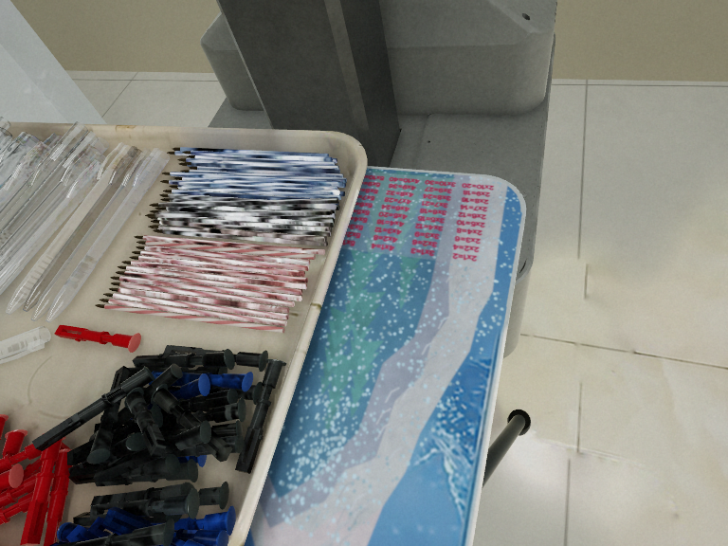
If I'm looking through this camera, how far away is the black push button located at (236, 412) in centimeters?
From the lens, the black push button located at (236, 412) is about 21.4 centimetres away.
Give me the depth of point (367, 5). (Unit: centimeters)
Point (367, 5) has a depth from the camera of 48.1 centimetres.
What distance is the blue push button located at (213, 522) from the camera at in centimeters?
In this image, the depth of the blue push button located at (213, 522) is roughly 19.6 centimetres.
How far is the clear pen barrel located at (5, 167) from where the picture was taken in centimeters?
Along the camera's viewing axis, the clear pen barrel located at (5, 167) is 33.9 centimetres out.
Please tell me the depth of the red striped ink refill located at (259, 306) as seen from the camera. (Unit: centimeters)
In camera coordinates, the red striped ink refill located at (259, 306) has a depth of 25.7 centimetres.
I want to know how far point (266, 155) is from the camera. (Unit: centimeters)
From where the picture was taken, point (266, 155) is about 32.1 centimetres away.
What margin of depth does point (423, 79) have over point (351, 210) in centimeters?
Depth-wise, point (423, 79) exceeds point (351, 210) by 35.2 centimetres.
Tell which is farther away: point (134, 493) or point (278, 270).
Of point (134, 493) and point (278, 270), the camera is farther from point (278, 270).
